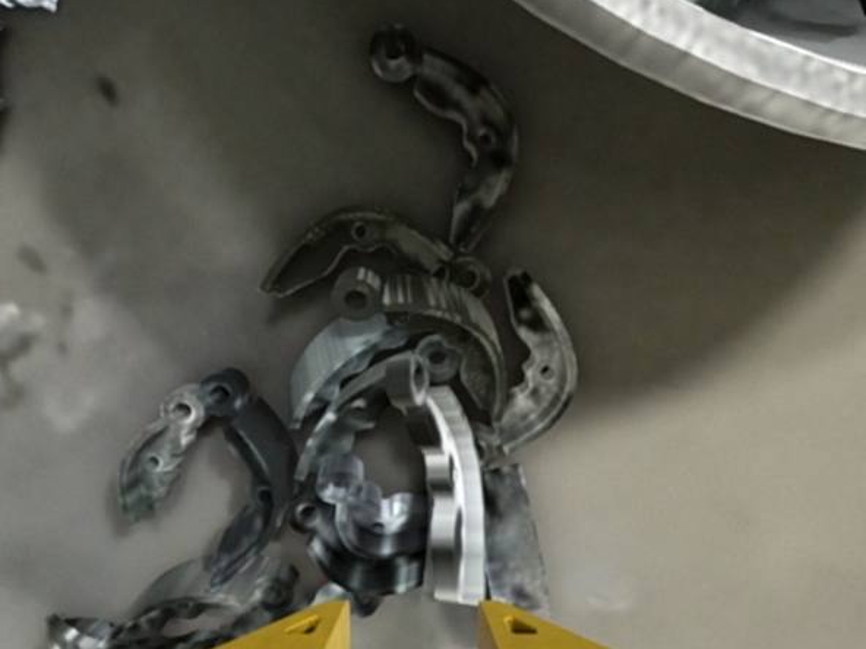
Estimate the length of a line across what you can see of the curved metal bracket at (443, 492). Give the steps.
Physical size ≈ 8.1 cm
Edge pixels: (420, 356), (463, 605)
Apparent size = √((463 − 420)² + (605 − 356)²) = 253 px
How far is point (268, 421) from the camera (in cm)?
16.6
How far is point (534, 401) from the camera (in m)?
0.157
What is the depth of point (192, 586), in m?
0.164
